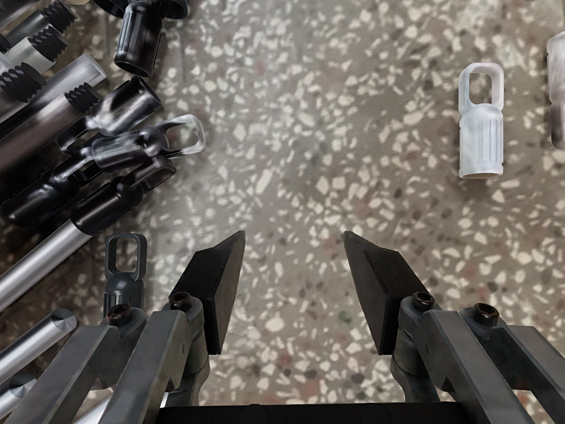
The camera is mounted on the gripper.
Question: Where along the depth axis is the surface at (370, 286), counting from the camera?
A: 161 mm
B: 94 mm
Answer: B: 94 mm

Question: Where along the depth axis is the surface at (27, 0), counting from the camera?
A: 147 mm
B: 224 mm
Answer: B: 224 mm

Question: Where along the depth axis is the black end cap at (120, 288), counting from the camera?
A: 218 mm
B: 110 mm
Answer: A: 218 mm

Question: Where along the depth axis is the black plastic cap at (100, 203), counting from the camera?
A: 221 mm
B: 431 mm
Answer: A: 221 mm

